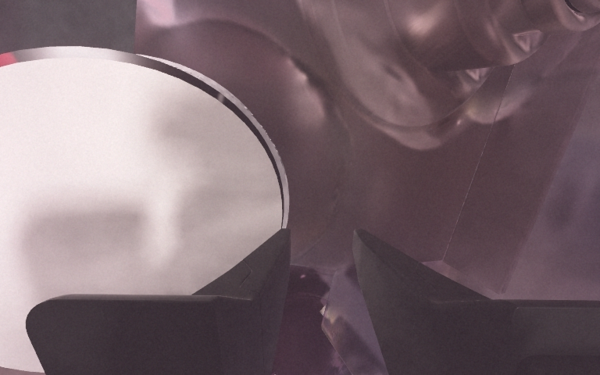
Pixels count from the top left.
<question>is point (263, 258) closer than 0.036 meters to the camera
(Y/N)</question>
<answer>N</answer>
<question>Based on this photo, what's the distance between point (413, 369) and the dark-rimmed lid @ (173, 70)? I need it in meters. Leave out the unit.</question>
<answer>0.124</answer>
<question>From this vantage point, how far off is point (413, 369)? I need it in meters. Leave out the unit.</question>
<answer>0.061</answer>
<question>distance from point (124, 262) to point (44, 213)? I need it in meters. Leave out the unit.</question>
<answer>0.033</answer>
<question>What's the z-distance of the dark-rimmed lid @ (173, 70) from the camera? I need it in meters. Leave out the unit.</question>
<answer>0.098</answer>
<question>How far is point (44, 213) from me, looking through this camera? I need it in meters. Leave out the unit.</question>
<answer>0.091</answer>
